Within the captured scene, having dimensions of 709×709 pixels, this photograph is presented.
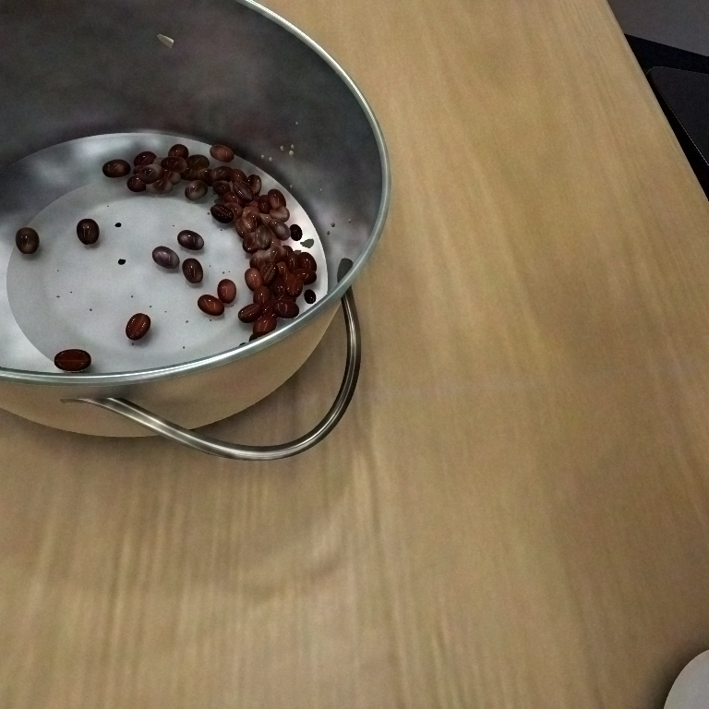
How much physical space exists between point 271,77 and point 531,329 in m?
0.125

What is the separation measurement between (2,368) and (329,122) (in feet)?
0.350

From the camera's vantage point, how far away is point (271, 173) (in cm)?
16.3

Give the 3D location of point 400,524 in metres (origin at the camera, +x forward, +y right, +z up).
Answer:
(0.130, 0.013, -0.049)

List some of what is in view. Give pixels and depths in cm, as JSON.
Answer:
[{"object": "coffee bean", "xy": [142, 326], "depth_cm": 12.8}]

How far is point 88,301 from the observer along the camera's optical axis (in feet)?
0.433

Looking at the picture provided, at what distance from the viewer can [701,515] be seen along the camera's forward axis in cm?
15.7

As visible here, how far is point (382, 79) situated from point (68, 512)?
216mm

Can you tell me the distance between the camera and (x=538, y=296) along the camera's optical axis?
0.594 ft

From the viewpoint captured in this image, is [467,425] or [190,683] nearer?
[190,683]

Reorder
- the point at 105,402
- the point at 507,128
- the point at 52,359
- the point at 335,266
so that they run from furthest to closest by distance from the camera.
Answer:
the point at 507,128 > the point at 335,266 > the point at 52,359 > the point at 105,402

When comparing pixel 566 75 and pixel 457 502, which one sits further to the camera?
pixel 566 75

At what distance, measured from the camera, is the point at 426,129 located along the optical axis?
0.679 ft

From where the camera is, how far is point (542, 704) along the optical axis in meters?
0.119

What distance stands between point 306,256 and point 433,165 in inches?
3.42

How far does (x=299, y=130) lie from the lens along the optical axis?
0.144 metres

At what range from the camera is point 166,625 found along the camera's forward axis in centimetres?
10.6

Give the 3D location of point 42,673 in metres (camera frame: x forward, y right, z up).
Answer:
(0.097, -0.067, -0.069)
